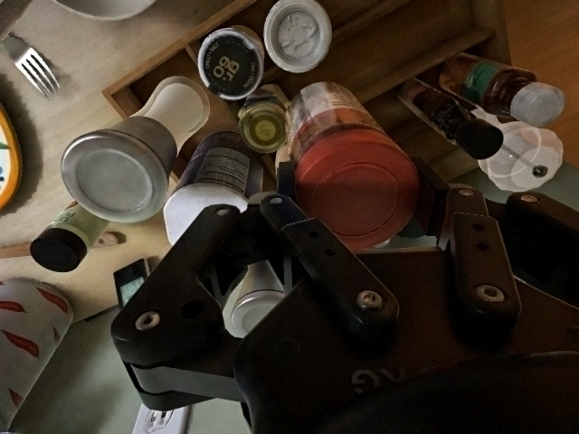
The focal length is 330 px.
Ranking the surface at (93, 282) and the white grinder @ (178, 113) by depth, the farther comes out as the surface at (93, 282).
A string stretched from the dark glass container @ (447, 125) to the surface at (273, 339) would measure 0.269 meters.
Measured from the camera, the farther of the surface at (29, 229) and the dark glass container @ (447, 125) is the surface at (29, 229).
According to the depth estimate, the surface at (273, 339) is 0.069 meters from the camera.
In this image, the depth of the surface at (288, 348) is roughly 0.067 meters.
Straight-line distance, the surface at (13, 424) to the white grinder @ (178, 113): 0.496 meters.
